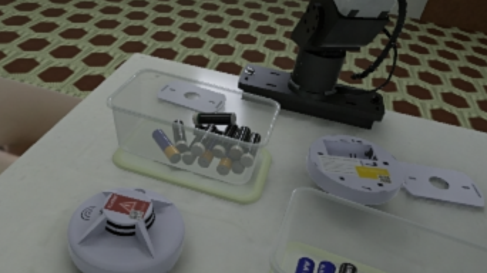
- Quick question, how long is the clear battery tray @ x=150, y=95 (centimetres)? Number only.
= 16.9
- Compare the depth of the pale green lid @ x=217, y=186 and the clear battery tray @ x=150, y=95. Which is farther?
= clear battery tray
